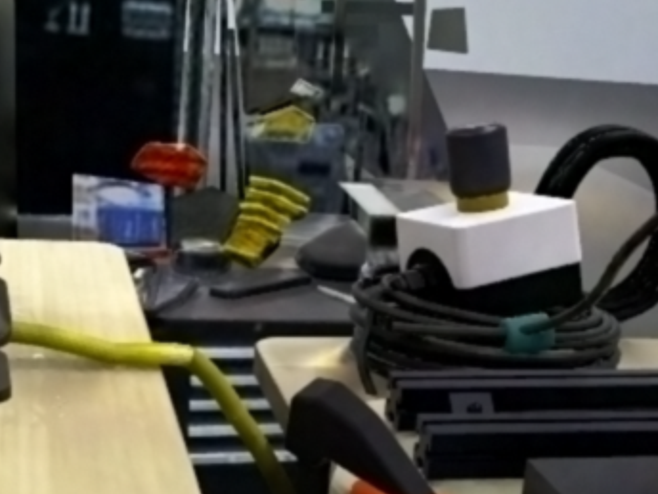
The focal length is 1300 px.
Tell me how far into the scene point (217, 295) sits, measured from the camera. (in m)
around 2.423 metres

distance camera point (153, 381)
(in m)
around 0.632 metres

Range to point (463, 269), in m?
around 0.685 metres

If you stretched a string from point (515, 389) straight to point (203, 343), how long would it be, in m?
around 1.779 metres

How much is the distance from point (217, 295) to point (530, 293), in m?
around 1.749 metres

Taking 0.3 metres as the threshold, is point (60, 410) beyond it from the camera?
yes

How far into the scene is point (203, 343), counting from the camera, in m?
around 2.342 metres

